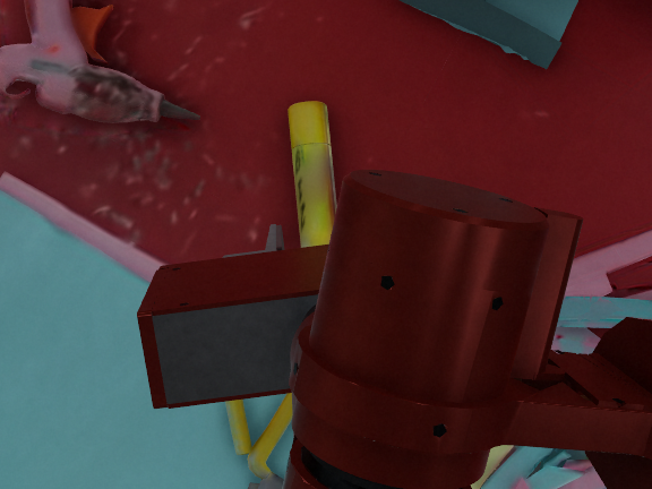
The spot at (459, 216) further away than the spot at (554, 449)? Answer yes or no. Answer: No
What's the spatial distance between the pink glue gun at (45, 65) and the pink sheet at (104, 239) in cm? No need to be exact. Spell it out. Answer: Eleven centimetres
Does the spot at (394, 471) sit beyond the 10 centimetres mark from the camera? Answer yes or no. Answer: Yes
